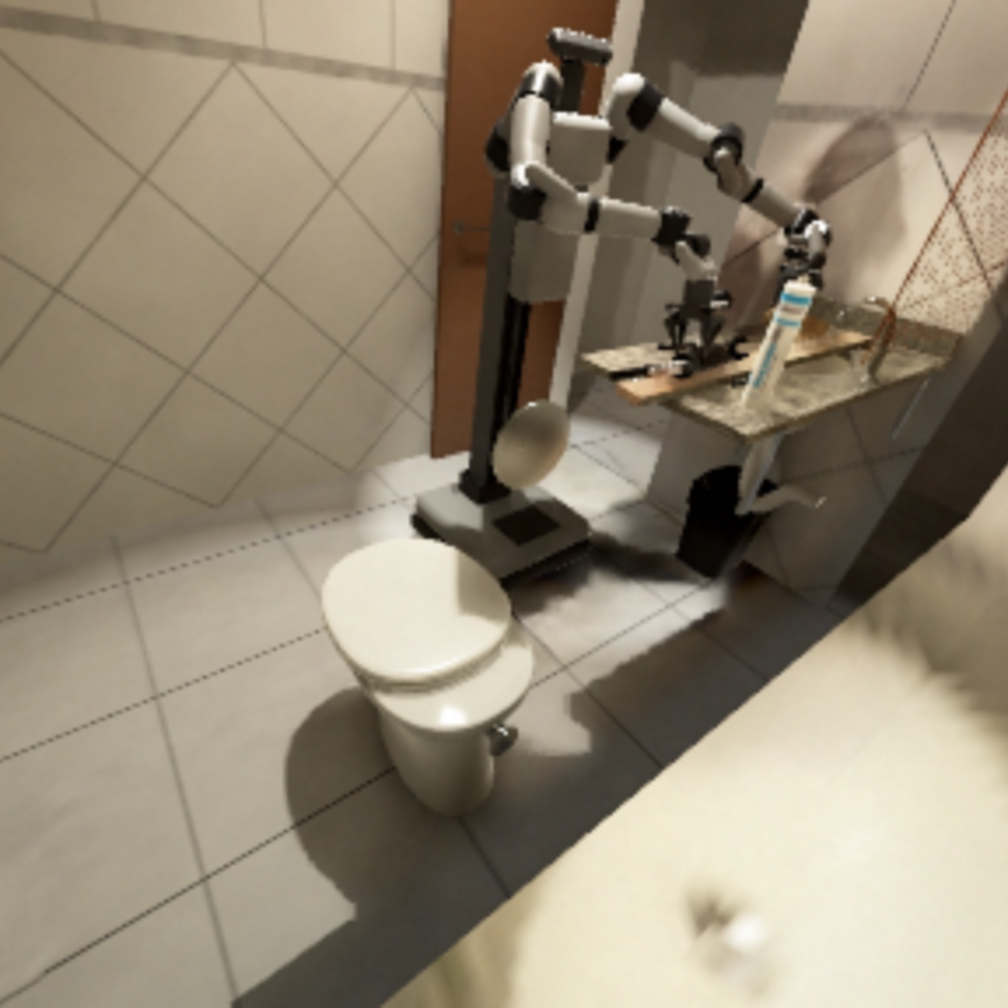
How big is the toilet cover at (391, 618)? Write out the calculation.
Physical size ~ 38.8 cm
Endpoints: (336, 646), (486, 571)
Size in pixels = sqrt((486 - 336)**2 + (646 - 571)**2) = 168 px
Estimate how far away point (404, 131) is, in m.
1.808
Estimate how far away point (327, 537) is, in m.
2.019
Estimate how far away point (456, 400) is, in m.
2.435
